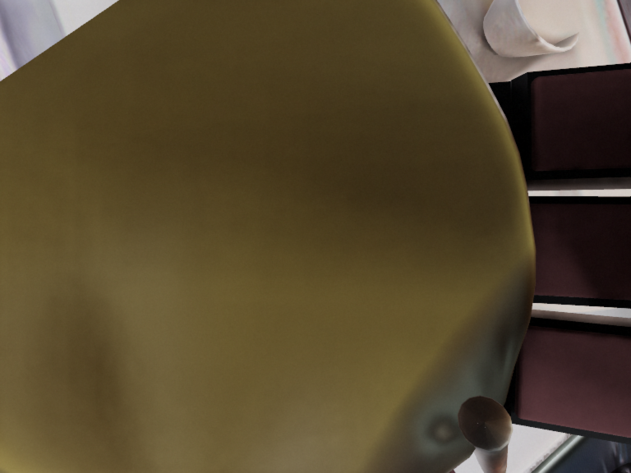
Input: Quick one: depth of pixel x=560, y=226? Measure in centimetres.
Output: Maybe 8.8 cm.
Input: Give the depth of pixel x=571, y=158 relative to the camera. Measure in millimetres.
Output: I'd estimate 85 mm.
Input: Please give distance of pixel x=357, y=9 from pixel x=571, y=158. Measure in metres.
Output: It comes to 0.062 m.
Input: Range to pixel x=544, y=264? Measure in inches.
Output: 3.5 in from the camera.
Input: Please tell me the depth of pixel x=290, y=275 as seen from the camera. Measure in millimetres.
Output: It's about 67 mm away.
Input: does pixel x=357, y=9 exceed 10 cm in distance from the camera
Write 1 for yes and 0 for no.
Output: 0
